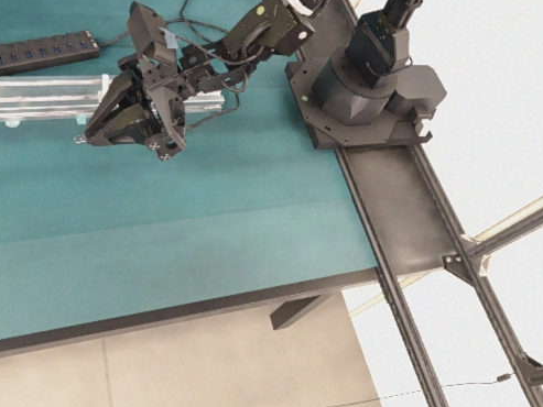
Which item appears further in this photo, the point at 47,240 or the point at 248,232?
the point at 248,232

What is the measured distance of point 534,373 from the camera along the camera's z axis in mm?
685

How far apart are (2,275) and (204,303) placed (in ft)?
0.82

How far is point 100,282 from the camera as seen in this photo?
0.58 metres

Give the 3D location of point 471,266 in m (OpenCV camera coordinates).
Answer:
(0.334, 0.106, 0.774)

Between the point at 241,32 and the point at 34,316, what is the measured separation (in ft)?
1.39

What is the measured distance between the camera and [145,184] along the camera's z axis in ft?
2.19

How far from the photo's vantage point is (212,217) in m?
0.68

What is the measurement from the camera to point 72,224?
602 mm

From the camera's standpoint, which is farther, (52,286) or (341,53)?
(341,53)

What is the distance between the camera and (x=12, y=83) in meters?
0.65

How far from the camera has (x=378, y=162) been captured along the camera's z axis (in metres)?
0.85

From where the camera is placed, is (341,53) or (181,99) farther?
(341,53)

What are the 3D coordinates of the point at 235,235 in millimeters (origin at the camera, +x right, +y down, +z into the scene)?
(-54, 48, 673)

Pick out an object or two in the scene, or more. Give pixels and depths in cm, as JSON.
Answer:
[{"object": "black usb hub", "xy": [8, 57], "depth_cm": 67.1}, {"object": "aluminium rail", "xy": [25, 91], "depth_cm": 64.2}]

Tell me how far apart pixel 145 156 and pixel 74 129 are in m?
0.11

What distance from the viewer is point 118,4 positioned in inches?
32.41

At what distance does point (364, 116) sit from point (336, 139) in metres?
0.06
